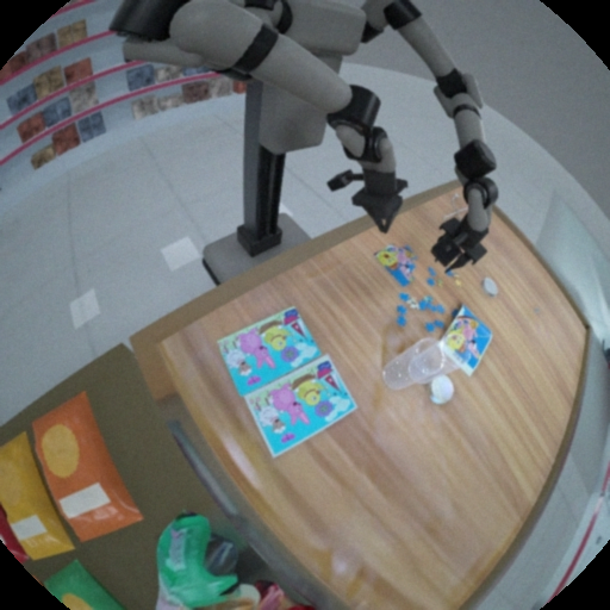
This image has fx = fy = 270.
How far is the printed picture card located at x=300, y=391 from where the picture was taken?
Relative to the camera, the printed picture card located at x=300, y=391 sits at a depth of 40.5 centimetres.
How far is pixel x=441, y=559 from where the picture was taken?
Relative to the camera, pixel x=441, y=559 sits at a depth of 27.4 centimetres.
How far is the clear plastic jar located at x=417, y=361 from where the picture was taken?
Relative to the camera, the clear plastic jar located at x=417, y=361 sits at a depth of 33.7 centimetres.
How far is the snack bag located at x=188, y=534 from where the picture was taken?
Relative to the camera, the snack bag located at x=188, y=534 sits at a depth of 24.6 centimetres.
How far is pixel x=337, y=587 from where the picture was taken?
Relative to the camera, pixel x=337, y=587 sits at a depth of 24.5 centimetres.
